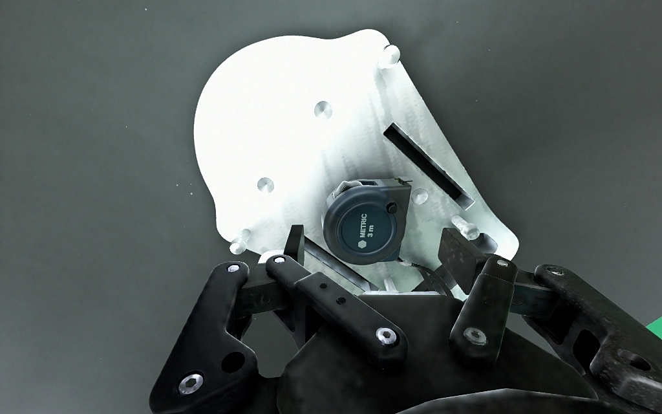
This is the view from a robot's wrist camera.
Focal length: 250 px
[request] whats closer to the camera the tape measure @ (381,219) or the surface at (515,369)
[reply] surface at (515,369)
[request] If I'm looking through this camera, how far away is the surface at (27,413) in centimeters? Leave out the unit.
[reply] 31.2
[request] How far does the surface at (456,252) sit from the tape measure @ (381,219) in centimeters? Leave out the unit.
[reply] 5.1
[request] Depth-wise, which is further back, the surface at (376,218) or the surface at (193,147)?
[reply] surface at (193,147)
